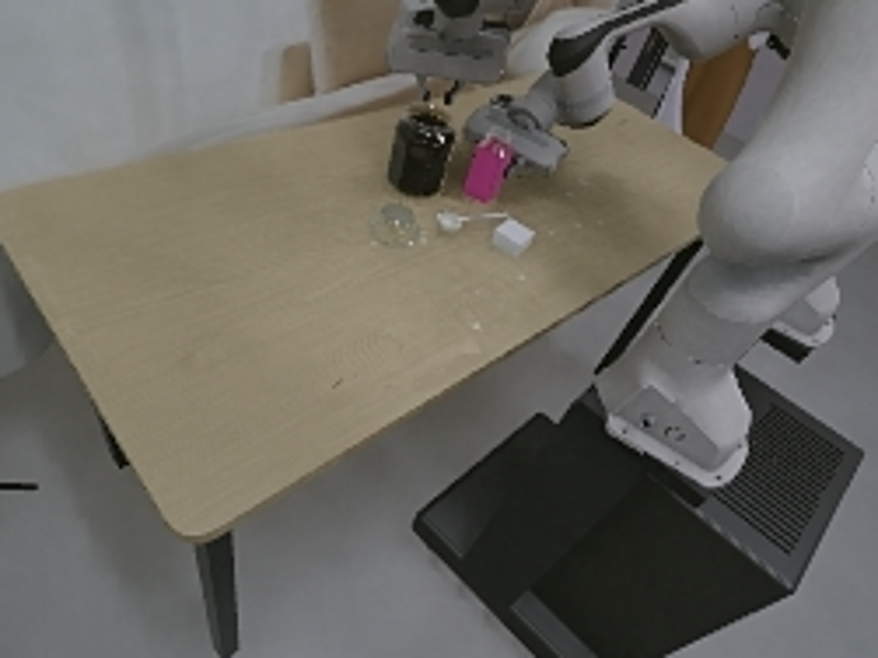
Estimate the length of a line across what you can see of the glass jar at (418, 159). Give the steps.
Physical size ≈ 17.4 cm
Edges: (409, 199), (432, 105)
Size in the image = sqrt((432 - 409)^2 + (199 - 105)^2) = 97 px
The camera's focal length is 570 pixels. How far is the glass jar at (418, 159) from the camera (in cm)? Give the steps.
Distance = focal length * physical size / size in the image = 570 * 17.4 / 97 = 102.2 cm
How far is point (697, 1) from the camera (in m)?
1.012
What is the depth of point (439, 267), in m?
0.983
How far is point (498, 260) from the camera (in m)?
1.027
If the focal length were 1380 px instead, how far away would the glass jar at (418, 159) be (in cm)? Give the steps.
Distance = focal length * physical size / size in the image = 1380 * 17.4 / 97 = 247.5 cm
